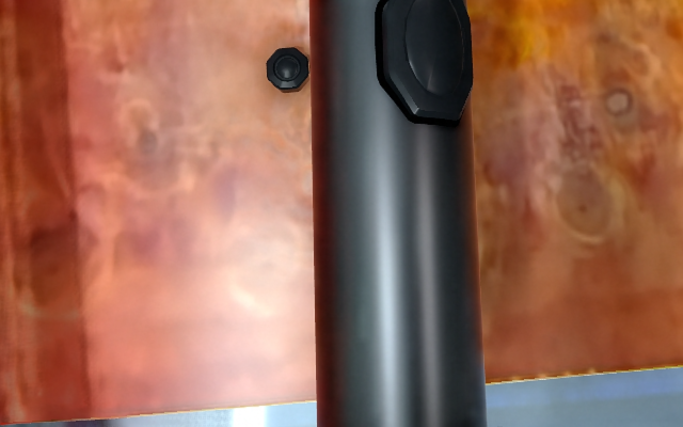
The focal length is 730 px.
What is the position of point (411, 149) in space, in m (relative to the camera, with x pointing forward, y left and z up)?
(0.103, -0.010, 0.009)

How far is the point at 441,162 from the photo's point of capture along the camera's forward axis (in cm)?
10.5

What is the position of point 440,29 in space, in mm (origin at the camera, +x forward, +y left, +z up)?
(105, -14, 27)

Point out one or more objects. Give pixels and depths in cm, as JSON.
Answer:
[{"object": "small black cap", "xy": [284, 77], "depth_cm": 24.2}]

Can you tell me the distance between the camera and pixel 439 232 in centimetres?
10.3

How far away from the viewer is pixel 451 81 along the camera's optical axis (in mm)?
105

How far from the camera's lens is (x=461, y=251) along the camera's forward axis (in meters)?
0.105

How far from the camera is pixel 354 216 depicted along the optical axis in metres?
0.104

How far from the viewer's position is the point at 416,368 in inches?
3.91

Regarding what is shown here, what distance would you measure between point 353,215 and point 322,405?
2.8 cm

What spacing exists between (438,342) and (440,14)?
47mm

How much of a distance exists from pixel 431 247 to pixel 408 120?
0.018 m

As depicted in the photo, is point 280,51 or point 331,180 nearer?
point 331,180

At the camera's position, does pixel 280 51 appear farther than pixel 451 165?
Yes

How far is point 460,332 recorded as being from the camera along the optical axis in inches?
4.04

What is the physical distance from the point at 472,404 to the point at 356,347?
18 mm

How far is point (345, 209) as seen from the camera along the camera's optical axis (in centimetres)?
10.5
